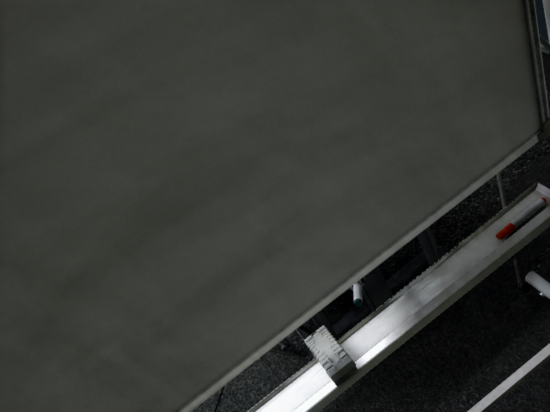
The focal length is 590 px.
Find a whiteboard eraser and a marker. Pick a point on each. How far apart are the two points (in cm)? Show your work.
Whiteboard eraser: at (324, 342), depth ≈ 120.9 cm
Marker: at (524, 217), depth ≈ 128.2 cm
Gap in the image plane ≈ 50.9 cm
Depth gap = 128.2 - 120.9 = 7.3 cm
Straight-line distance = √(gap in the image plane² + depth gap²) = √(50.9² + 7.3²) = 51.4 cm
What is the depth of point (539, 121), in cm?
112.0
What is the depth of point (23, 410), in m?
0.891
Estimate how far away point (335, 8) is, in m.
0.795
